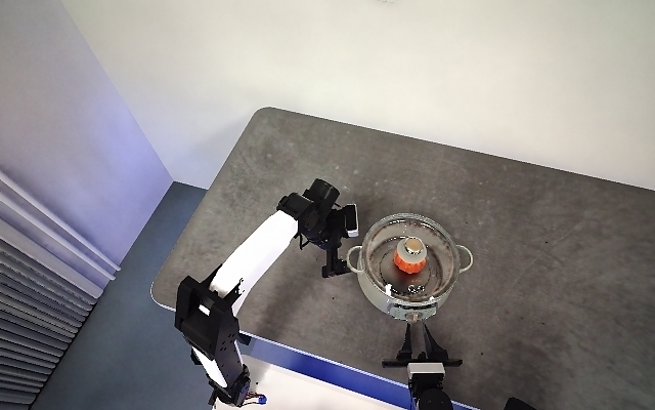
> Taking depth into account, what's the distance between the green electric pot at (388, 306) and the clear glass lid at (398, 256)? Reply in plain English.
Straight-line distance, the green electric pot at (388, 306) to the clear glass lid at (398, 256): 4.9 in.
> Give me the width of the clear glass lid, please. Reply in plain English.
Measured across, the clear glass lid comes to 9.2 in.
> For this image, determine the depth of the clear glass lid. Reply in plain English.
The camera sees the clear glass lid at a depth of 34.9 in.
